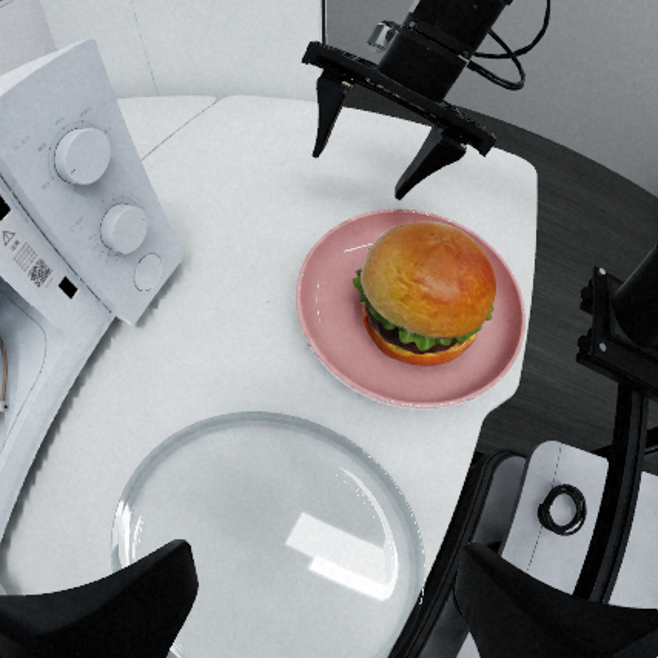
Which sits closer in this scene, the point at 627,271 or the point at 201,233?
the point at 201,233

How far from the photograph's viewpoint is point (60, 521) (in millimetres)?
222

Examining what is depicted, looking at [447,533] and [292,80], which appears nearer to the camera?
[292,80]

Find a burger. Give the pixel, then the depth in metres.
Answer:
[413,288], 0.217 metres

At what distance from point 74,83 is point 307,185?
305 mm

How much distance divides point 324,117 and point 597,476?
0.609 m

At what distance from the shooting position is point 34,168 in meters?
0.145

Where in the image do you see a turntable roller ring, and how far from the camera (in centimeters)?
[2,402], 22.4 centimeters

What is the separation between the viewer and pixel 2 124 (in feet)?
0.356

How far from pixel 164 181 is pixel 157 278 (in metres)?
0.223

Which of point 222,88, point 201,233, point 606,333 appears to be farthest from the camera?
point 222,88

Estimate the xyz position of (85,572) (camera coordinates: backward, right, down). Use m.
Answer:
(-0.202, -0.218, 0.216)

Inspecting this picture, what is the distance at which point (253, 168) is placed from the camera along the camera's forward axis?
436 mm

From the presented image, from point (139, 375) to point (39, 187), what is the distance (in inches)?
7.62

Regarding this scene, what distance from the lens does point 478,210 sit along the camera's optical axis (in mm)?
389

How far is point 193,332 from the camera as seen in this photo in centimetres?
31.5

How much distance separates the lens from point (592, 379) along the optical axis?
40.86 inches

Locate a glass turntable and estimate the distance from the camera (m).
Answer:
[302,504], 0.236 m

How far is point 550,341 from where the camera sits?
1.121 metres

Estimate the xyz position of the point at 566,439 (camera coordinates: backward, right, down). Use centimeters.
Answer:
(-94.3, 79.8, 37.5)
